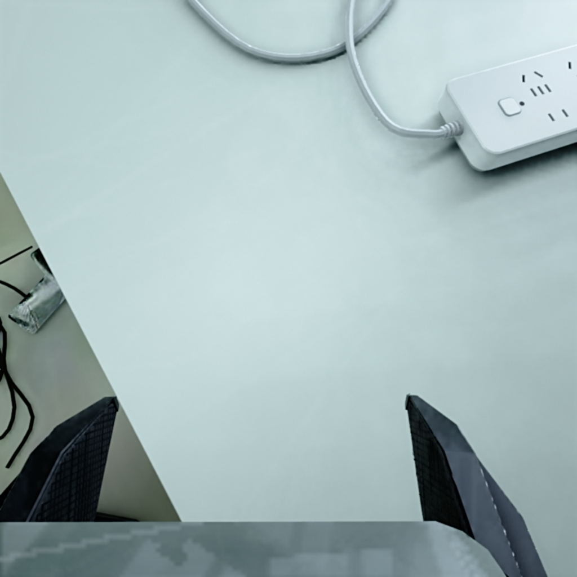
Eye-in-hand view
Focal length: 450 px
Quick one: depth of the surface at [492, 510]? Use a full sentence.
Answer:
The z-distance from the camera to the surface at [492, 510] is 3.5 inches.
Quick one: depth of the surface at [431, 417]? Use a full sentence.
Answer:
The z-distance from the camera to the surface at [431, 417] is 4.6 inches.
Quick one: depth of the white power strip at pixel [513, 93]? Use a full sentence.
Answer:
The z-distance from the camera to the white power strip at pixel [513, 93] is 12.6 inches.
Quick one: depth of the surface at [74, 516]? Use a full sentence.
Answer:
The z-distance from the camera to the surface at [74, 516] is 4.2 inches.
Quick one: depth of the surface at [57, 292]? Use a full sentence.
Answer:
The z-distance from the camera to the surface at [57, 292] is 37.7 inches.
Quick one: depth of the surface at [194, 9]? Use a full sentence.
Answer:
The z-distance from the camera to the surface at [194, 9] is 14.5 inches.
